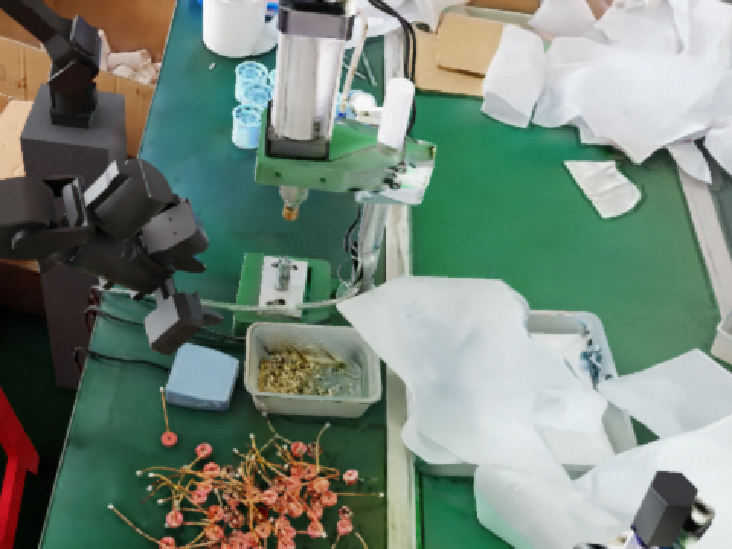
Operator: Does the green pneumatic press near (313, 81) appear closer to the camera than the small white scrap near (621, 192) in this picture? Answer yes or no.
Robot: yes
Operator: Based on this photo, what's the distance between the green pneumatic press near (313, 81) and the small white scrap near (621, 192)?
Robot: Roughly 0.80 m in a straight line.
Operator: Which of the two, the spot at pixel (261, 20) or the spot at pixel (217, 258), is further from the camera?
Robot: The spot at pixel (261, 20).
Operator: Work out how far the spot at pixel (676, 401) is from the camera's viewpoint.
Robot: I'd say 1.26 m.
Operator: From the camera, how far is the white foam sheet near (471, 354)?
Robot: Around 1.23 m.
